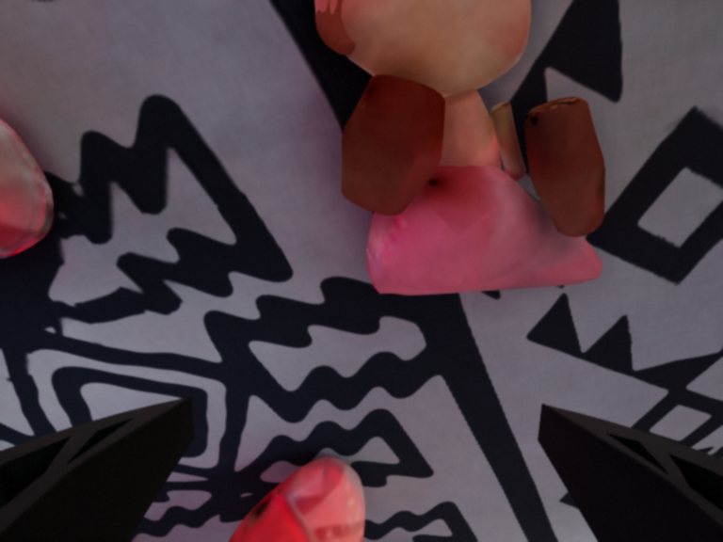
the doll near (x=412, y=97) distance from lens (inches): 3.8
the point at (x=454, y=167) distance from lens (inches): 4.6
the point at (x=361, y=114) distance from viewpoint (inches): 4.0
